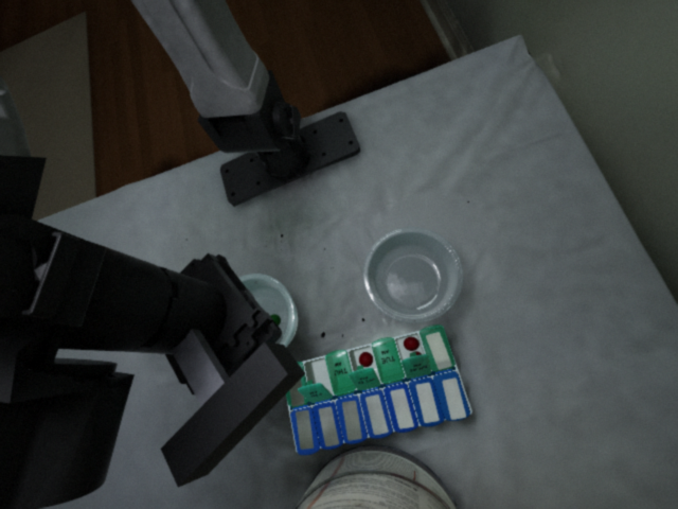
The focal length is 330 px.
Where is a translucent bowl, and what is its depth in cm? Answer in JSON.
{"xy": [421, 274], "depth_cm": 38.4}
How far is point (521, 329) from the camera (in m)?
0.352
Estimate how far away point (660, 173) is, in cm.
62.9
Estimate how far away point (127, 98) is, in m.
1.647
